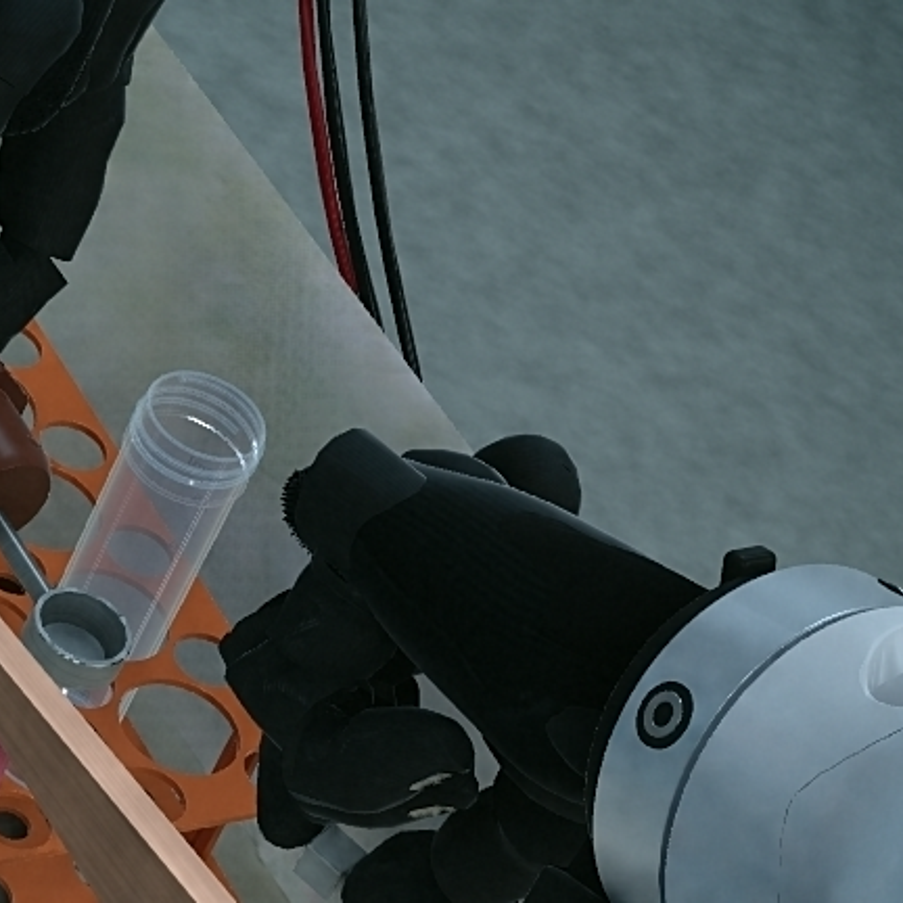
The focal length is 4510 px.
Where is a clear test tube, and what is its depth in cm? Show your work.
Pixel: (168, 538)
Edges: (104, 485), (215, 540)
Size in pixels = sqrt((215 - 104)^2 + (540 - 485)^2) = 124 px
True size ≈ 2.9 cm
Distance = focal length * true size / size in pixels = 4510 * 2.9 / 124 = 105.5 cm
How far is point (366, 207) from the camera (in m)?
2.62
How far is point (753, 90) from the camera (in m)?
2.86
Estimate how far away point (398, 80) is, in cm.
272.7
